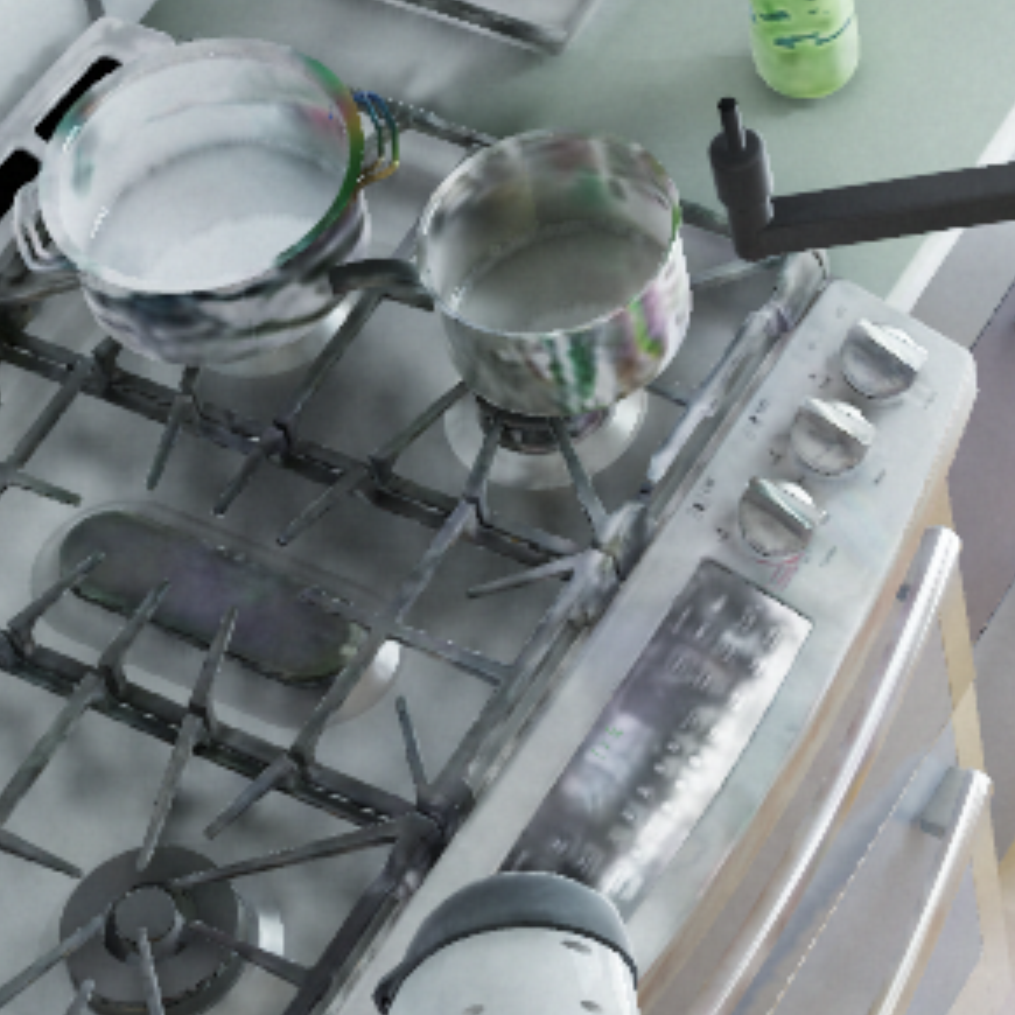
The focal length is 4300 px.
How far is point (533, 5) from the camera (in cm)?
306.2
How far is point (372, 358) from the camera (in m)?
2.958
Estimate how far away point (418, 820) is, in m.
2.640
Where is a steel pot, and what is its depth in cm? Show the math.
Location: (589, 302)
Edges: (451, 171), (626, 394)
Size in pixels = sqrt((626 - 451)^2 + (394 - 171)^2) = 283 px
Physical size: about 18.9 cm
Depth = focal length * physical size / size in pixels = 4300 * 18.9 / 283 = 287.2 cm
